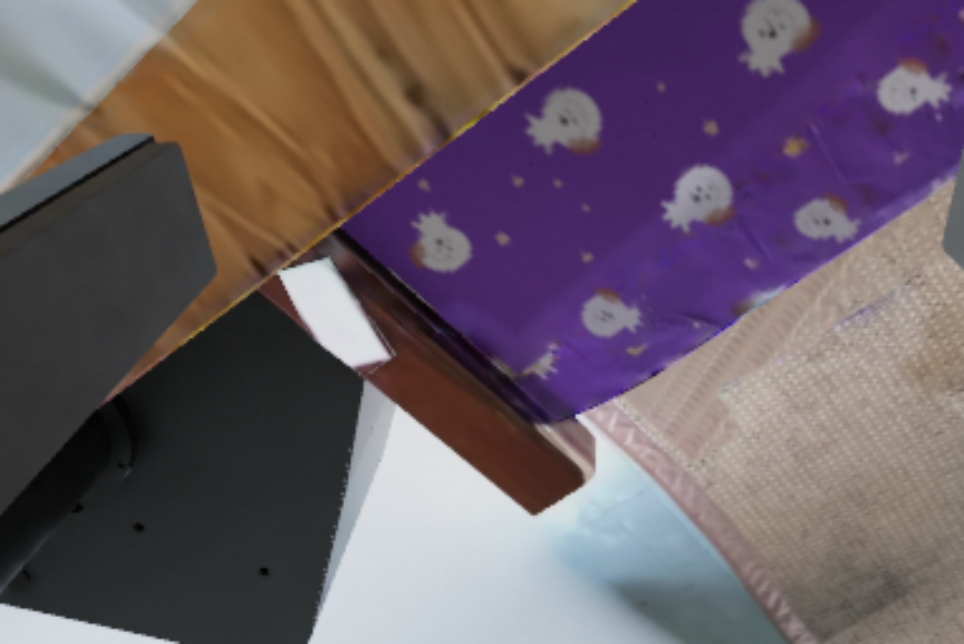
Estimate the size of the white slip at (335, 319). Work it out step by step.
Physical size ≈ 9.6 cm
Edges: (298, 265), (370, 370)
Size in pixels = √((370 − 298)² + (370 − 265)²) = 127 px
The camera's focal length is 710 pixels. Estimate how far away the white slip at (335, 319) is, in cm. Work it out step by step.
Distance = focal length × physical size / size in pixels = 710 × 9.6 / 127 = 53.7 cm
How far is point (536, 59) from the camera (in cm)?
13.8
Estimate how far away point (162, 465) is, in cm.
67.1
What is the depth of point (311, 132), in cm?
14.6
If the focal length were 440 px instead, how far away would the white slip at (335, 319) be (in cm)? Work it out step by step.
Distance = focal length × physical size / size in pixels = 440 × 9.6 / 127 = 33.3 cm
